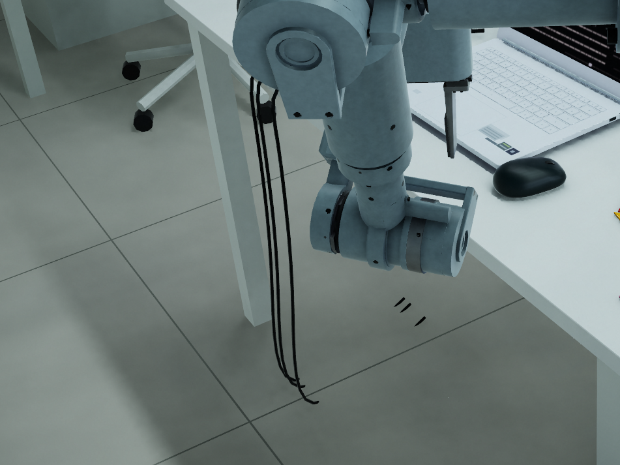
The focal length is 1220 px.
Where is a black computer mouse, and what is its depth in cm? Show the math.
Location: (522, 176)
Endpoints: (492, 183), (563, 169)
Span in pixels = √((563 − 492)² + (183 − 169)²) = 72 px
Real span ≈ 9.4 cm
Depth = focal length × real span ÷ span in pixels = 1220 × 9.4 ÷ 72 = 159.3 cm
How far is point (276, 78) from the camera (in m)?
0.770
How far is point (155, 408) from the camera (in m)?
2.436
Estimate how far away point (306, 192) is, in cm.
306.7
